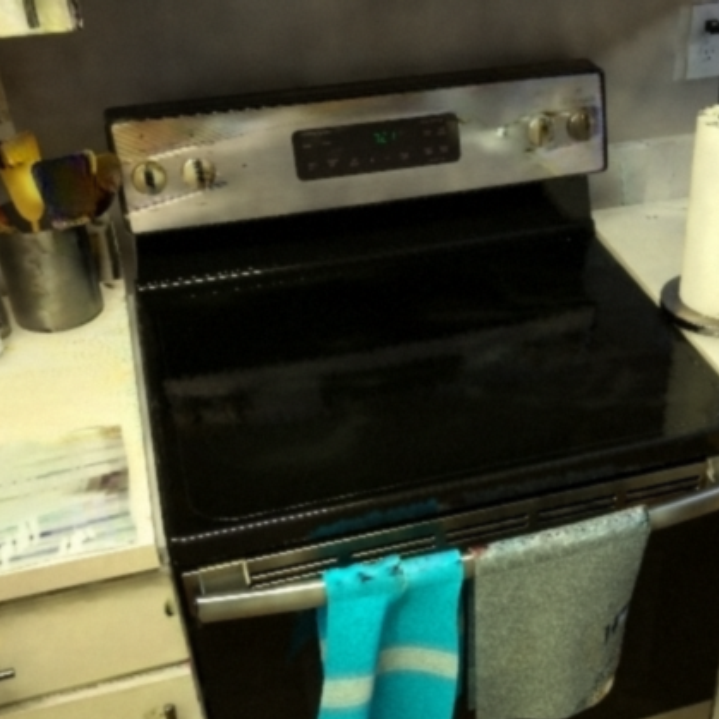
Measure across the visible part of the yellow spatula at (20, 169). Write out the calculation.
Physical size ≈ 11.4 cm
Endpoints: (10, 137), (37, 219)
Size in pixels = √((37 - 10)² + (219 - 137)²) = 86 px
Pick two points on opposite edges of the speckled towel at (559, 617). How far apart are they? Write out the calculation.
Physical size ≈ 21.8 cm
Endpoints: (468, 617), (626, 617)
Size in pixels = 626 - 468 = 158 px
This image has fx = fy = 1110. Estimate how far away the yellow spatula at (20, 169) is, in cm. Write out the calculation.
Depth = focal length × physical size / size in pixels = 1110 × 11.4 / 86 = 147.1 cm
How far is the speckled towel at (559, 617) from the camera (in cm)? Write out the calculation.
Depth = focal length × physical size / size in pixels = 1110 × 21.8 / 158 = 153.2 cm
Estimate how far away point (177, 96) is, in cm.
163.1
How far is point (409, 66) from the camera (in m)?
1.72
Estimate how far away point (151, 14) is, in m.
1.56
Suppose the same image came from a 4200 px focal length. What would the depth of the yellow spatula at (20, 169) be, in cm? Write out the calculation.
Depth = focal length × physical size / size in pixels = 4200 × 11.4 / 86 = 556.7 cm
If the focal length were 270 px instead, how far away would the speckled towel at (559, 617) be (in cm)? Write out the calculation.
Depth = focal length × physical size / size in pixels = 270 × 21.8 / 158 = 37.3 cm
